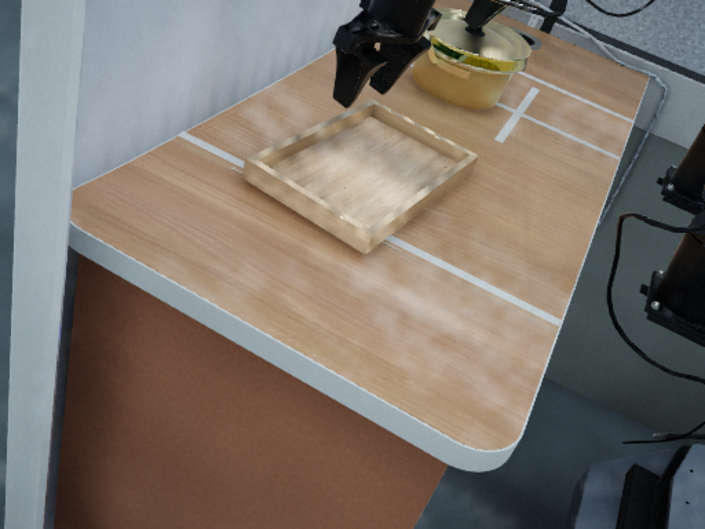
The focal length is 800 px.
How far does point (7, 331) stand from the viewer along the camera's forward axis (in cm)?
154.8

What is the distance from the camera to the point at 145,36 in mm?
718

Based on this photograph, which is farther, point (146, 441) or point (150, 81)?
point (146, 441)

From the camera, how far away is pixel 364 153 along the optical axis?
92.1cm

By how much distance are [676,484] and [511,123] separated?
64.1 cm

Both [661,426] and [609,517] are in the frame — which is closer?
[609,517]

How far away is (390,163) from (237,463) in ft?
1.229

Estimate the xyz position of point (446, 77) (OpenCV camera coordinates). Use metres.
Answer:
(0.129, -0.255, 1.092)

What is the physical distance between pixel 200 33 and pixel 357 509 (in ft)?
1.595

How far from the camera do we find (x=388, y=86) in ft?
2.839

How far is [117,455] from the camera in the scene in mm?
855

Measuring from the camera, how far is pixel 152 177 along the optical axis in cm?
78.2

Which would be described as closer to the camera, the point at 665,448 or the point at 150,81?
the point at 150,81

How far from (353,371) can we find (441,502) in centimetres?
95.7

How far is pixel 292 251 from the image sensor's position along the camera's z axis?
2.463 ft

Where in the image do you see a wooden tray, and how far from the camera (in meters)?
(361,154), 0.916 meters

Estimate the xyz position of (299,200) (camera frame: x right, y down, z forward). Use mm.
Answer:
(-52, -63, 791)

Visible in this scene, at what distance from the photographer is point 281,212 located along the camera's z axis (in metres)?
0.795
